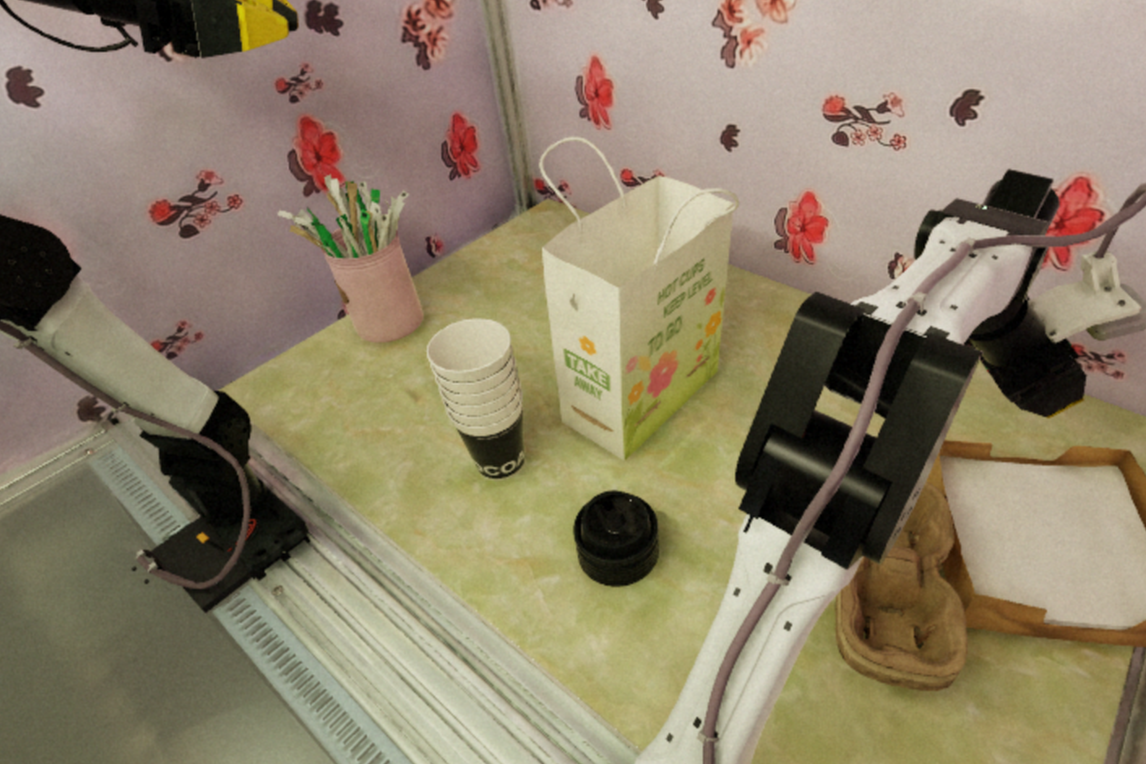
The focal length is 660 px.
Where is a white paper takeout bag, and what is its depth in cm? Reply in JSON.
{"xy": [625, 292], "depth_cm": 65.0}
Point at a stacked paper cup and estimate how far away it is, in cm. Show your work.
Location: (466, 357)
Opposite edges: (426, 351), (509, 351)
Span in the image = 509 - 426 = 83 px
True span ~ 9.2 cm
Depth = focal length * true span / span in the image = 660 * 9.2 / 83 = 73.2 cm
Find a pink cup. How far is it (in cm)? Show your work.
Location: (392, 304)
Opposite edges: (342, 300), (411, 278)
Span in the image = sqrt((411 - 342)**2 + (300 - 278)**2) = 72 px
True span ~ 10.4 cm
Depth = focal length * true span / span in the image = 660 * 10.4 / 72 = 95.3 cm
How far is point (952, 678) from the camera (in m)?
0.555
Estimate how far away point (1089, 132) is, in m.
0.712
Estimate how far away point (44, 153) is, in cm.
76.6
